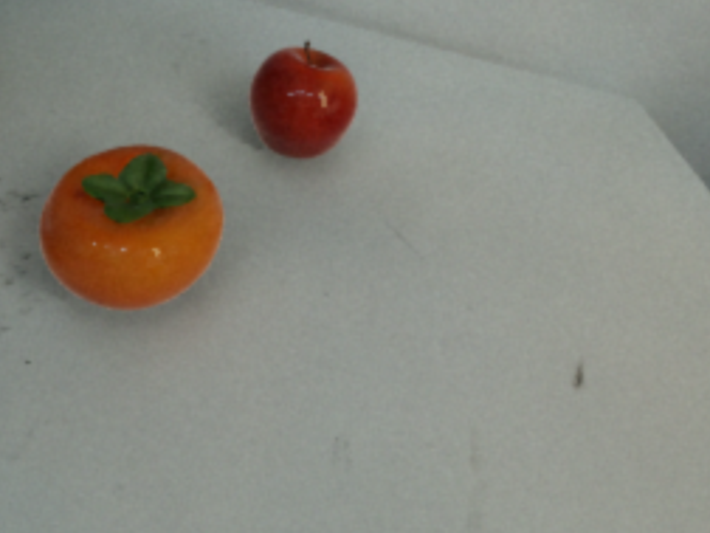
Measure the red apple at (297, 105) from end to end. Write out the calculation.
Actual span ≈ 7.9 cm
Edges: (262, 141), (340, 62)
Span in pixels = √((340 − 262)² + (141 − 62)²) = 111 px
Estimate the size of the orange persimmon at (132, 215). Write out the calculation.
Actual span ≈ 8.4 cm
Edges: (132, 143), (132, 310)
Span in pixels = 310 − 143 = 167 px
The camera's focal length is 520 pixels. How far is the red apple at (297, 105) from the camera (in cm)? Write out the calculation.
Depth = focal length × actual span ÷ span in pixels = 520 × 7.9 ÷ 111 = 37.0 cm
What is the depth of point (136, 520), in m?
0.196
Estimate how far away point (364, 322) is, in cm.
29.4
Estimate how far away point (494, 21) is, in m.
0.622
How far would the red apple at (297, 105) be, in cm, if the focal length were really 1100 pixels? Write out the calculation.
Depth = focal length × actual span ÷ span in pixels = 1100 × 7.9 ÷ 111 = 78.3 cm
